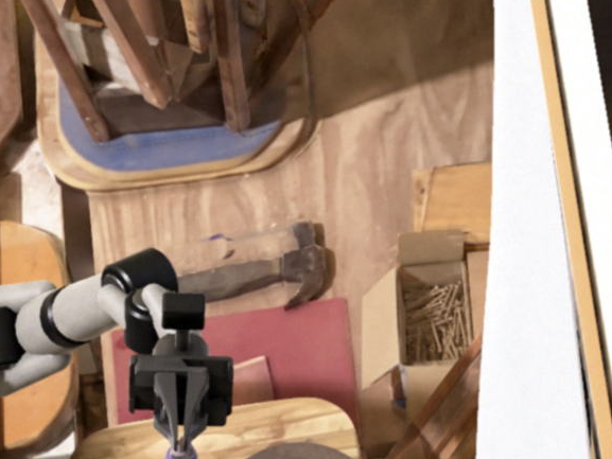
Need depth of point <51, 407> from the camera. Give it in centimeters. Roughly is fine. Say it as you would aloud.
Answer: four hundred eighty-two centimetres
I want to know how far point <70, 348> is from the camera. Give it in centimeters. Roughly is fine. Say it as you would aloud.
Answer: four hundred forty-one centimetres
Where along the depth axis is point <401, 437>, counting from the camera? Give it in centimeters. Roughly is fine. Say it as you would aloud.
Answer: four hundred sixty-five centimetres
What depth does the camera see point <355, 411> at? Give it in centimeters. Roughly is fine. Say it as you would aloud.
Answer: four hundred seventy-seven centimetres
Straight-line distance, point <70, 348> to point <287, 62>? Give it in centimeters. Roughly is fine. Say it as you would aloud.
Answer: seventy-four centimetres
